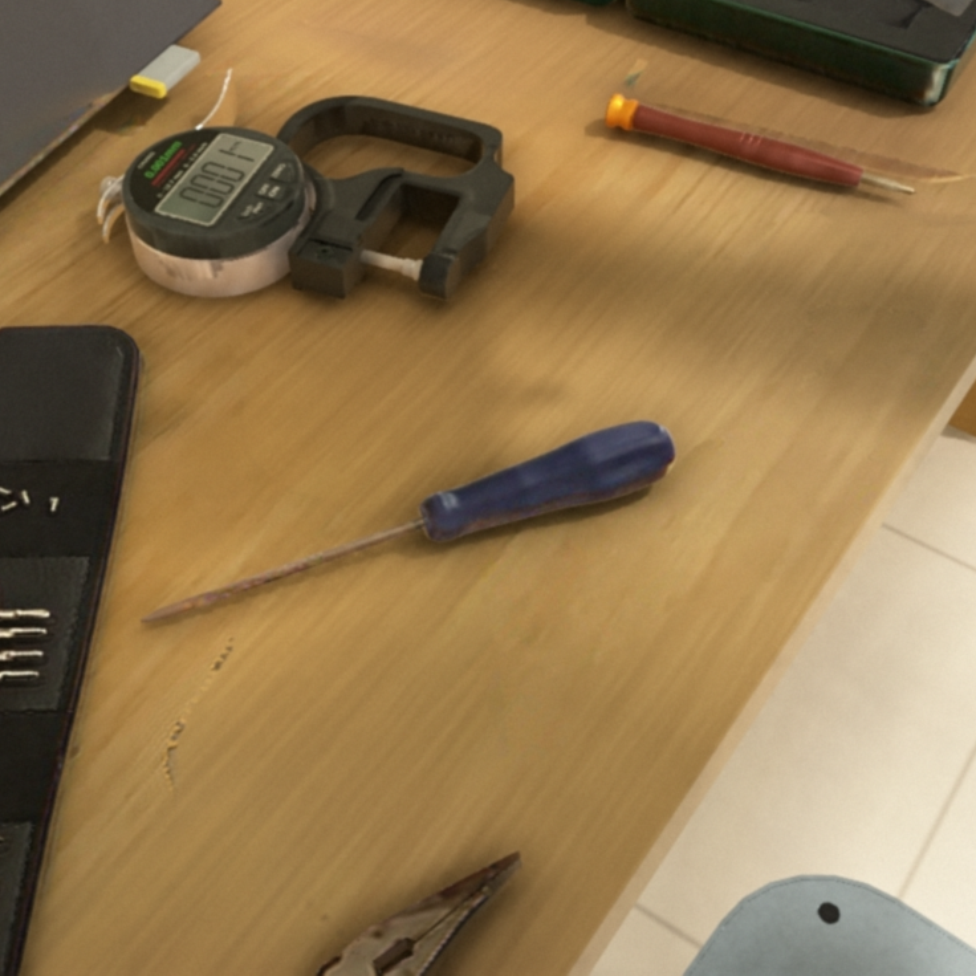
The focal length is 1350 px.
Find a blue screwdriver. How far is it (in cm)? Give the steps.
Location: (552, 486)
Endpoints: (142, 618), (673, 441)
Size in the image = √((673 - 142)² + (618 - 441)²) = 560 px
True size ≈ 14.3 cm
Depth = focal length × true size / size in the image = 1350 × 14.3 / 560 = 34.5 cm
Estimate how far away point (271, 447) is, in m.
0.38
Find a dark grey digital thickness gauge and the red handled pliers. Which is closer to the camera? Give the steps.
Dark grey digital thickness gauge: pixel (198, 190), depth ≈ 41.2 cm
Red handled pliers: pixel (428, 919), depth ≈ 28.1 cm
Compare the depths: 28.1 < 41.2
Closer to the camera: red handled pliers
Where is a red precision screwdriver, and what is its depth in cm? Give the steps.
Location: (622, 110)
Endpoints: (607, 108), (912, 188)
Size in the image = √((912 - 607)² + (188 - 108)²) = 315 px
True size ≈ 10.8 cm
Depth = focal length × true size / size in the image = 1350 × 10.8 / 315 = 46.3 cm
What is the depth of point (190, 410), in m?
0.39
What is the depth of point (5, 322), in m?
0.41
